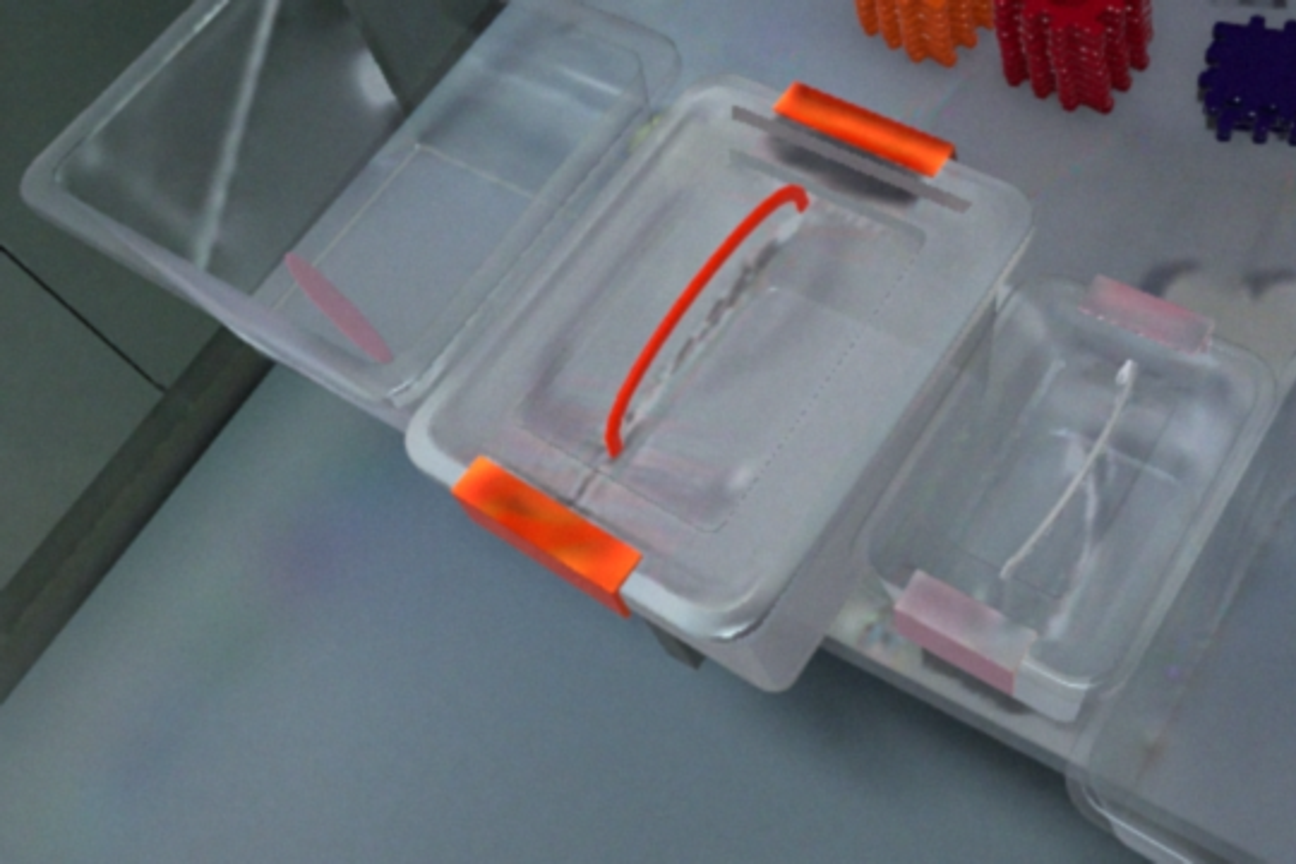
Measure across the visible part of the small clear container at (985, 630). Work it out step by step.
Physical span ≈ 13.6 cm
Edge pixels: (957, 666), (1157, 298)
Apparent span = sqrt((1157 - 957)^2 + (666 - 298)^2) = 419 px
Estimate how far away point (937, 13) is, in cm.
57.3
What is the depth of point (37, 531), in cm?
108.9
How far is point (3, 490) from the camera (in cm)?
104.7
